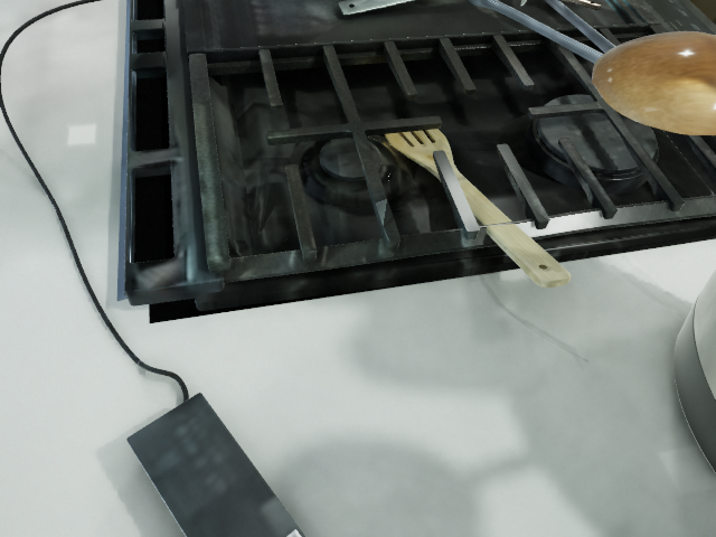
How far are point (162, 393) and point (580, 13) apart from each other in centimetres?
58.3

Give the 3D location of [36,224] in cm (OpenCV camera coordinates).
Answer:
(-24.7, -3.4, 47.2)

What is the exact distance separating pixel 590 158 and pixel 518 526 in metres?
0.339

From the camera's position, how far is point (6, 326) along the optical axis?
1.361ft

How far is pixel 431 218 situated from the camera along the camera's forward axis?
1.726ft

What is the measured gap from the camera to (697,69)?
0.261 meters

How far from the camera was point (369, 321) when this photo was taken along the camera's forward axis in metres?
0.433

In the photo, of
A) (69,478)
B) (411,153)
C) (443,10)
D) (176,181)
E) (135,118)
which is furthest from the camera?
(443,10)

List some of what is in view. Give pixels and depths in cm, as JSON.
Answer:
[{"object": "brown wooden ladle", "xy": [642, 68], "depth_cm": 27.0}, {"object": "stovetop grate", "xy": [455, 239], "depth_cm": 45.6}, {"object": "thin power adapter cable", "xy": [185, 389], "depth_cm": 38.4}]

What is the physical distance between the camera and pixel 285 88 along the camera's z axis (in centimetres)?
64.6

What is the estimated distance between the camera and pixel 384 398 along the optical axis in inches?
15.60

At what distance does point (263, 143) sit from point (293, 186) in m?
0.125

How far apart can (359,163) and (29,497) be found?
1.146 ft

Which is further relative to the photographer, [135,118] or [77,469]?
[135,118]

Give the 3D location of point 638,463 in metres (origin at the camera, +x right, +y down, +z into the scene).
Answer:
(0.173, 0.120, 0.378)

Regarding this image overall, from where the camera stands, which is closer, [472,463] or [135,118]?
[472,463]

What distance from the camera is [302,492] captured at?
0.356 m

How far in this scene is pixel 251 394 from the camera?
0.393 metres
